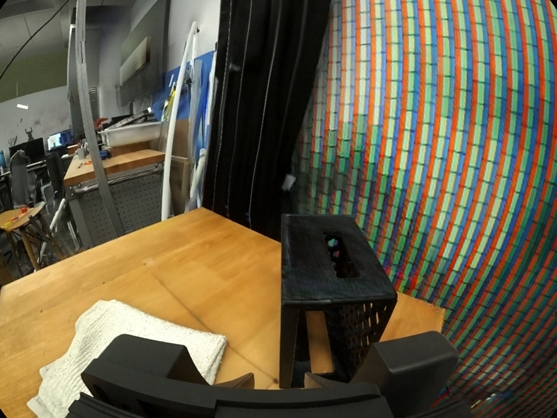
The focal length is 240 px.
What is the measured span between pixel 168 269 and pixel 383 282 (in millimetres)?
344

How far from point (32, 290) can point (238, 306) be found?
407 millimetres

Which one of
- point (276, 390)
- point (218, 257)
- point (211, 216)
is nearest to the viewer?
point (276, 390)

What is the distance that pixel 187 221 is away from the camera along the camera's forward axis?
1.755 ft

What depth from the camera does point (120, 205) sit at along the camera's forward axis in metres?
0.910

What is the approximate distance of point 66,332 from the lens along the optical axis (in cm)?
20.2

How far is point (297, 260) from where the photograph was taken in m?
0.176

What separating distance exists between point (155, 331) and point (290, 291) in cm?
19.6

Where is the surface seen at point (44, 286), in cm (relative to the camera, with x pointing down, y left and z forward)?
(14.3, 43.5, 26.7)

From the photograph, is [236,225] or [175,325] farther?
[236,225]

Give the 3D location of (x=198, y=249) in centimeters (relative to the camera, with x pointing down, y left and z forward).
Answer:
(7.6, 15.3, 42.9)

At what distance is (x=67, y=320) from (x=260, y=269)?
32.9 centimetres

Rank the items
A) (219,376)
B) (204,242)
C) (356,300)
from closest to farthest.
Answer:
(356,300), (219,376), (204,242)

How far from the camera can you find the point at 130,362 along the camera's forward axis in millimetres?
35

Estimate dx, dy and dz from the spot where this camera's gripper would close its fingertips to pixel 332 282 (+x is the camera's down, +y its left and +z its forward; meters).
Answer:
(-0.060, -0.036, 0.024)

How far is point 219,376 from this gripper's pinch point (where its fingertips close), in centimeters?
11.5

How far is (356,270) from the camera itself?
0.168 meters

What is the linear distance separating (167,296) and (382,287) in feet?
0.966

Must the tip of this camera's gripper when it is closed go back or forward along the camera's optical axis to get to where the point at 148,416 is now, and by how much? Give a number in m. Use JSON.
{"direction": "back", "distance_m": 0.098}

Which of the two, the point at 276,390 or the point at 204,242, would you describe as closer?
the point at 276,390

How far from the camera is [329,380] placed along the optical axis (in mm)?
90

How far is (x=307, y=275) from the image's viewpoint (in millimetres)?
160

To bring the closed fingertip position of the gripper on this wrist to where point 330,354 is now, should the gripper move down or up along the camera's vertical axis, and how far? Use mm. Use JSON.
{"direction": "down", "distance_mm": 51}

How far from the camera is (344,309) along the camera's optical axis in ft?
0.836

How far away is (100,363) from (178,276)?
35.2 cm

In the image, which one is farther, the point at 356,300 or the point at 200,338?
the point at 200,338

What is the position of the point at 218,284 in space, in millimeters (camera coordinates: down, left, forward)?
(115, 91, 339)
